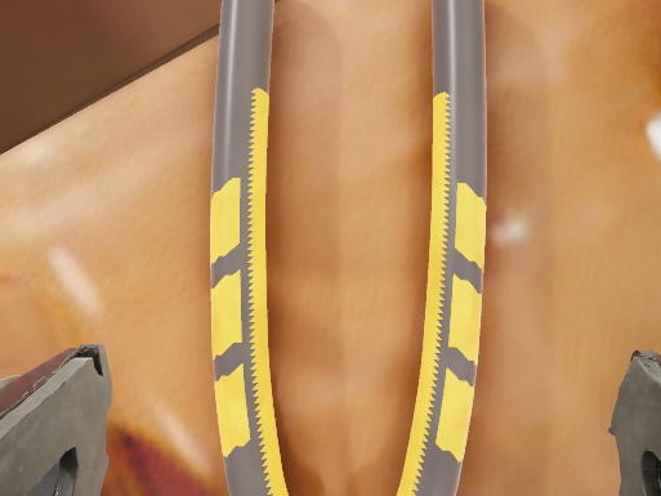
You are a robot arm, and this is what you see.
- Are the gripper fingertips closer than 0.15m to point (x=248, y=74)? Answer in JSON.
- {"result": true}
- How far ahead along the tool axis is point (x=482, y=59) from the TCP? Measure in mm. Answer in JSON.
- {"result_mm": 77}
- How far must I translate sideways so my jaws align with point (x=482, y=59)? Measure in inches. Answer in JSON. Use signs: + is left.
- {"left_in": -1.1}
